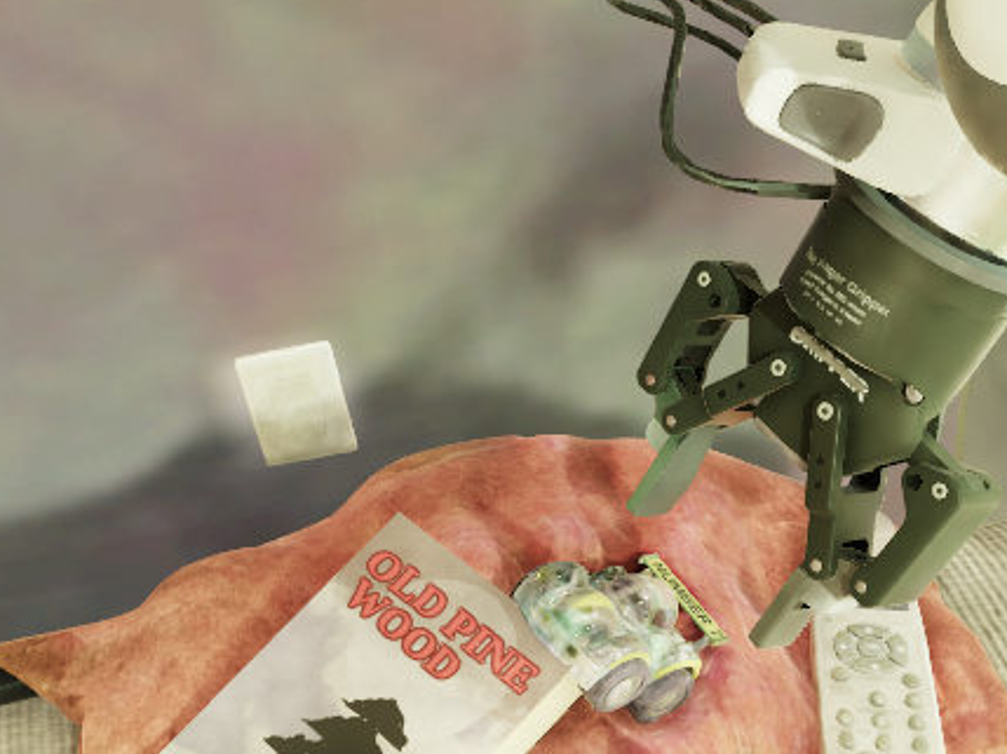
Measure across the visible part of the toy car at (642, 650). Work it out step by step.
Physical size ≈ 7.8 cm
Edge pixels: (566, 561), (685, 700)
Size in the image = √((685 - 566)² + (700 - 561)²) = 183 px
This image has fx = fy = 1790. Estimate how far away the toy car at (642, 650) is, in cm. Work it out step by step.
Depth = focal length × physical size / size in the image = 1790 × 7.8 / 183 = 76.3 cm
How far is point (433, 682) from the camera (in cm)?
70.7
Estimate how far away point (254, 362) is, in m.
1.298
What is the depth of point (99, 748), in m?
0.761
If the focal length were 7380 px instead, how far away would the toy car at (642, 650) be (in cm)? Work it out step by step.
Depth = focal length × physical size / size in the image = 7380 × 7.8 / 183 = 314.6 cm
